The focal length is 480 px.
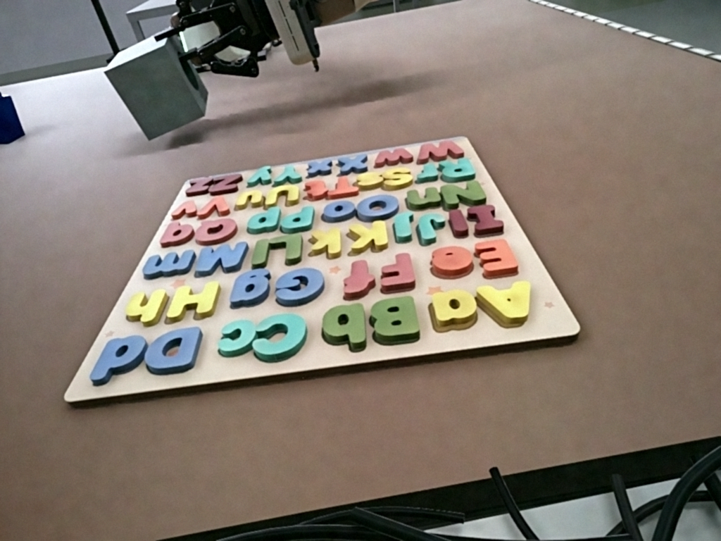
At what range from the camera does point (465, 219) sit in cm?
36.5

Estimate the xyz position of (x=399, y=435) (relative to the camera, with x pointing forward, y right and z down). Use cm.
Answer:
(23.3, 1.9, 8.0)

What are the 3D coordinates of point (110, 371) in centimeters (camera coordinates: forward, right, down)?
(28.5, -14.9, 6.0)

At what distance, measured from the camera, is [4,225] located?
19.80 inches

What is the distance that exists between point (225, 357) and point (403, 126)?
0.376 m

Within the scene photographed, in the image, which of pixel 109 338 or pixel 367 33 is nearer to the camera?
pixel 109 338

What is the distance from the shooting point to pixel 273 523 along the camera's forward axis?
216 millimetres

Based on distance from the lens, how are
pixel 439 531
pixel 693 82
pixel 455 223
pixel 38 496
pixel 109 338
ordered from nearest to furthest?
pixel 439 531 < pixel 38 496 < pixel 109 338 < pixel 455 223 < pixel 693 82

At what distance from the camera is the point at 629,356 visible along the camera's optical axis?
0.250 meters

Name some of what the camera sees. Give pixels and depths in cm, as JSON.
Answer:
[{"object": "wooden letter", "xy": [460, 228], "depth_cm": 34.7}, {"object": "grey block", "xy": [160, 101], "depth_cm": 58.0}]

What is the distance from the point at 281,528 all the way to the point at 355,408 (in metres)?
0.068

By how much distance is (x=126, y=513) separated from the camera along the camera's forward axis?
221mm

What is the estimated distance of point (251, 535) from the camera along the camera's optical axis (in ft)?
0.656

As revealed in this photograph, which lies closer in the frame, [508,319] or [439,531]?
[439,531]

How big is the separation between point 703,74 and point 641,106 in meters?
0.120

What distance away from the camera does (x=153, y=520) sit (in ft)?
0.711

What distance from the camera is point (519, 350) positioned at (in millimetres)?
264

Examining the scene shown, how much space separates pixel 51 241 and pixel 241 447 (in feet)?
1.115
